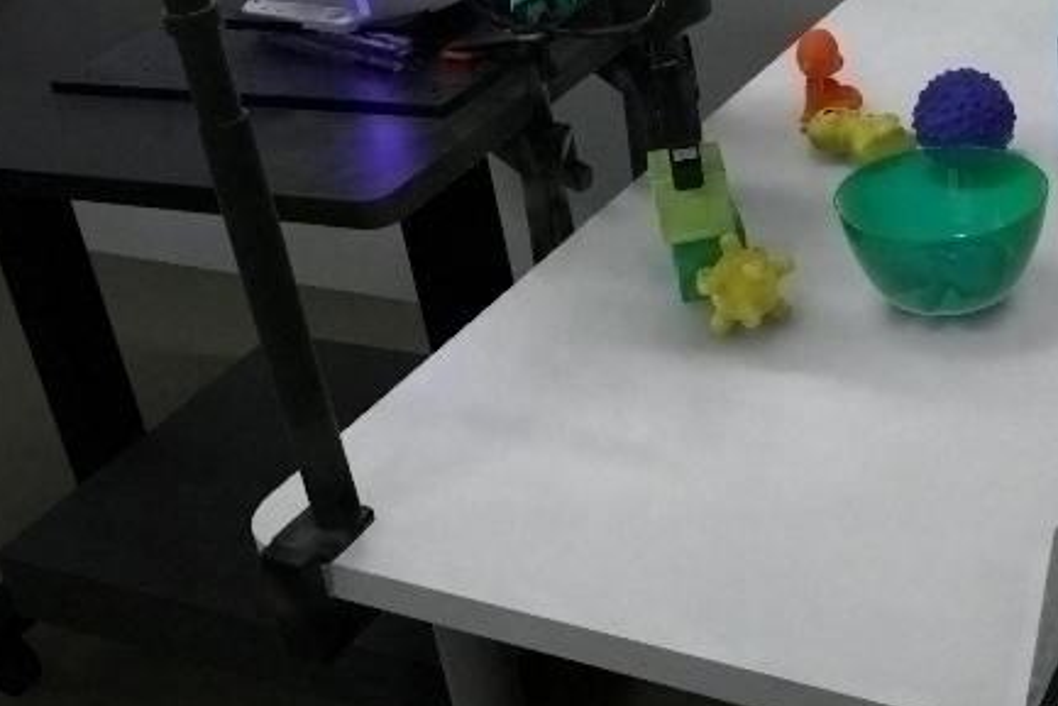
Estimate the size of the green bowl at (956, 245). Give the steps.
Real size ≈ 13.5 cm
Edge pixels: (842, 230), (1040, 230)
Size in pixels = 1040 − 842 = 198 px
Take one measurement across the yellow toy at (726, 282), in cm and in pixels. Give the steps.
Real size ≈ 5.9 cm
Edge pixels: (698, 279), (779, 288)
Size in pixels = √((779 − 698)² + (288 − 279)²) = 81 px
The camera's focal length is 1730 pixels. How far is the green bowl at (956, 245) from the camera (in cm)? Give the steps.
Distance = focal length × real size / size in pixels = 1730 × 13.5 / 198 = 118.0 cm
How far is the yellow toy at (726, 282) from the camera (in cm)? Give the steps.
Distance = focal length × real size / size in pixels = 1730 × 5.9 / 81 = 126.0 cm
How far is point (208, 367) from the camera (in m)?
2.65
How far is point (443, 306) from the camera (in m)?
1.69
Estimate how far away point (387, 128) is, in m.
1.43
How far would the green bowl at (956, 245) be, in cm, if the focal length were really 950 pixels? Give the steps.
Distance = focal length × real size / size in pixels = 950 × 13.5 / 198 = 64.8 cm
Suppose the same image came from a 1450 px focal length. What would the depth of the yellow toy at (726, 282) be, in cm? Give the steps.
Distance = focal length × real size / size in pixels = 1450 × 5.9 / 81 = 105.6 cm
